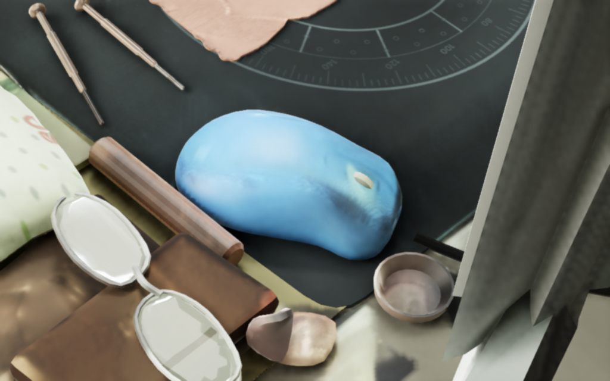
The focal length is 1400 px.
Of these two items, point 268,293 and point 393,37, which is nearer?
point 268,293

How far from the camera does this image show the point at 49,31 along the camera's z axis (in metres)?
0.819

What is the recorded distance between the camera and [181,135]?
2.567ft

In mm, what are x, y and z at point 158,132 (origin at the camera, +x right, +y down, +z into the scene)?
(-82, -32, 782)

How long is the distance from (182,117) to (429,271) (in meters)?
0.170

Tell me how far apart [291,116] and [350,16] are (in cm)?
13.0

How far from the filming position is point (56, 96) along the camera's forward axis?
794 mm

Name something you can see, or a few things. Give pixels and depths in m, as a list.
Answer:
- blue mouse (308, 185): 0.722 m
- small pinkish dish (422, 280): 0.727 m
- glasses (89, 221): 0.688 m
- precision screwdriver (124, 38): 0.822 m

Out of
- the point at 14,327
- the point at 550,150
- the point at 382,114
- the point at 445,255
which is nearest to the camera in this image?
the point at 550,150

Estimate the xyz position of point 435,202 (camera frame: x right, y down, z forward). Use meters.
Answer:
(0.071, 0.007, 0.765)

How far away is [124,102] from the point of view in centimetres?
79.6

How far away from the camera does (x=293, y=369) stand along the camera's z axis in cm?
68.7

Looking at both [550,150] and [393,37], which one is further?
[393,37]

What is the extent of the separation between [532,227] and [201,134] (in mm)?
452

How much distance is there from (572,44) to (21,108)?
52.6 cm

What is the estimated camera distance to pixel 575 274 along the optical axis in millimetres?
329

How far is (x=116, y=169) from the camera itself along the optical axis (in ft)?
2.429

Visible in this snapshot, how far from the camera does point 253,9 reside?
0.856m
